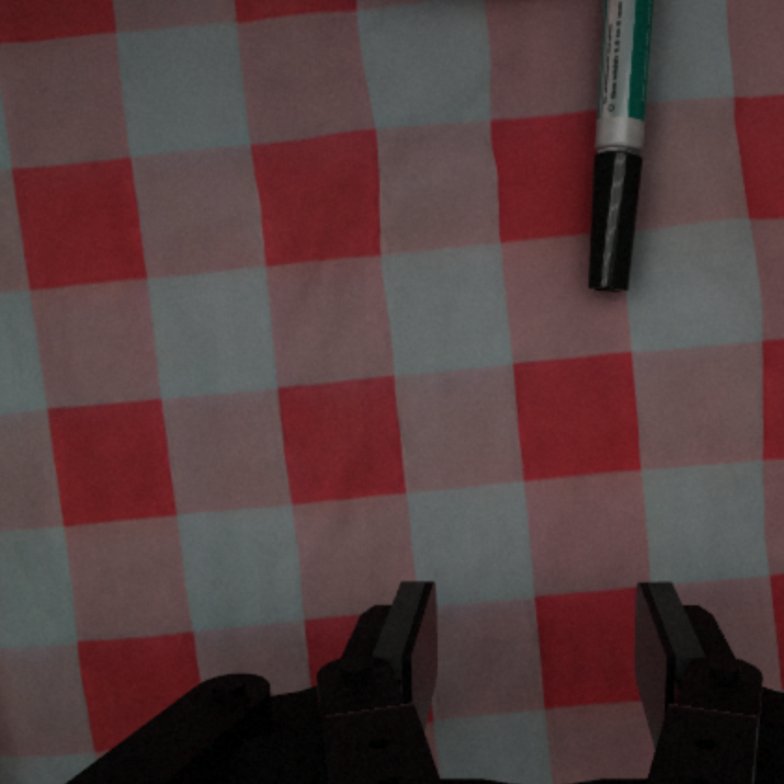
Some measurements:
Q: Q: in the gripper's own frame, how should the end effector translate to align with the marker pen at 628,107? Report lengths in millimeters. Answer in a sentence.
A: The offset is 31 mm to the right and 117 mm up.
Q: vertical gripper-frame offset to the point at 429,38? Report lengths in millimeters. Tell me briefly.
A: Target offset 141 mm up.
Q: how much do we translate the arm in the plane normal to the approach direction to target the point at 514,438
Report lengths in millimeters. Tell me briefly.
A: Approximately 6 mm to the left and 8 mm up.
Q: Please report the left/right offset of the point at 429,38 from the gripper. Report lengths in millimeters. Answer in a sentence.
A: I'd say 35 mm to the left.
Q: What's the approach distance from the fingertips to the marker pen at 628,107? Report lengths in millimeters. Tell me briefly.
A: Approximately 141 mm.
Q: How far are the tips of the gripper jaws from the point at 736,503? Report lengths in millimeters. Answer in a sentence.
A: I estimate 154 mm.
